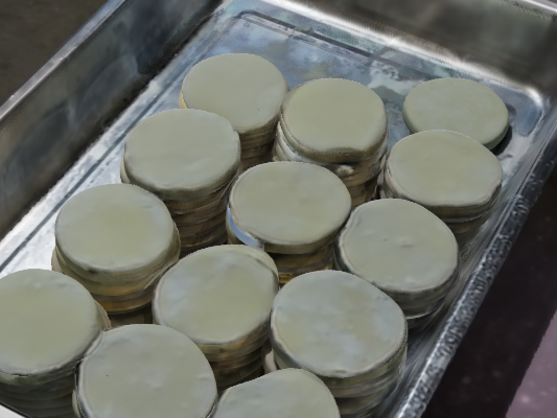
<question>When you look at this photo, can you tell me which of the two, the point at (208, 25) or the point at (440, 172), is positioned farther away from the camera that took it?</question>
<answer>The point at (208, 25).</answer>
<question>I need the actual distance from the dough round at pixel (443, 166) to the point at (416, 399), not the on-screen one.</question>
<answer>0.178 metres.</answer>
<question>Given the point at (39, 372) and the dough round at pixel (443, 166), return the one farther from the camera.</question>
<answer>The dough round at pixel (443, 166).</answer>
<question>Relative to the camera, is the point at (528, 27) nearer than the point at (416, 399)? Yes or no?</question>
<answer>No.</answer>
